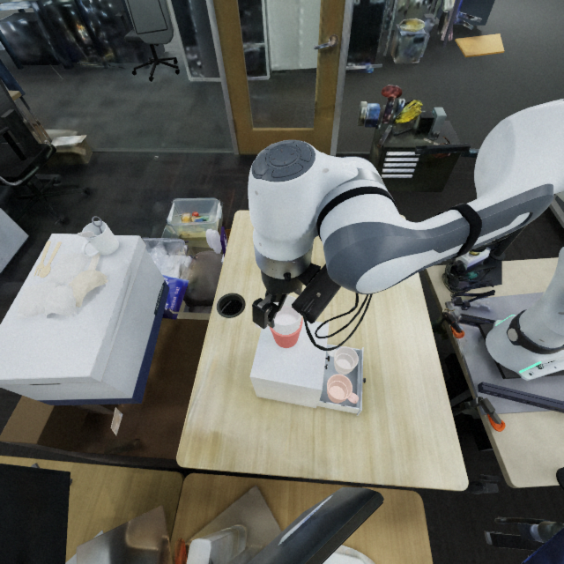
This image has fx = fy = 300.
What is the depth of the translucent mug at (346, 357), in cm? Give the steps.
Physical size ≈ 6.6 cm
Opposite edges: (334, 364), (356, 353)
Size in pixels = √((356 − 334)² + (364 − 353)²) = 25 px
Depth = focal length × physical size ÷ size in pixels = 300 × 6.6 ÷ 25 = 79.2 cm
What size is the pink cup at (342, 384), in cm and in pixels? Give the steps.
Physical size ≈ 6.5 cm
Opposite edges: (342, 374), (342, 401)
Size in pixels = 401 − 374 = 27 px
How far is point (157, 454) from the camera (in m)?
1.062
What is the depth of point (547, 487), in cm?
139.7
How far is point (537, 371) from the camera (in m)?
0.860
